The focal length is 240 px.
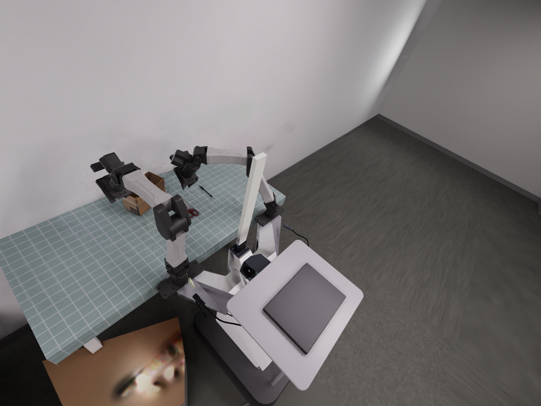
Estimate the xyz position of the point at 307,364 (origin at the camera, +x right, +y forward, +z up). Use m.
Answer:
(0.135, 0.896, -0.598)

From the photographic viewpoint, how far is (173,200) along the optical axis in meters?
0.768

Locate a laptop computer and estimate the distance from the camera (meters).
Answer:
(306, 319), 0.992 meters

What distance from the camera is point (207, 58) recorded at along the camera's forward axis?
1.267m

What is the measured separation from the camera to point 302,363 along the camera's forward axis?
89.6 centimetres

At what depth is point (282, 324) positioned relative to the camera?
3.142 feet

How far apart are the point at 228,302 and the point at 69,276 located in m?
0.657

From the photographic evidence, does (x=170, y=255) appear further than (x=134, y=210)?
No

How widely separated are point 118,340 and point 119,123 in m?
0.991

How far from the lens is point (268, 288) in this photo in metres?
1.070

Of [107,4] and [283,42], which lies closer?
[107,4]

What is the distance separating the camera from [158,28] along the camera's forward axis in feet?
3.320

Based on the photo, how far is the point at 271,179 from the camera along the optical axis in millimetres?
2781

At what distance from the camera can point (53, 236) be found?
108.7 centimetres

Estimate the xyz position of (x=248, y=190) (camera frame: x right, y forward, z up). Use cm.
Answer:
(-8.5, 92.4, 4.9)

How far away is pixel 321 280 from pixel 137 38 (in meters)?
1.292

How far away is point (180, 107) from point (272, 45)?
74.9 cm
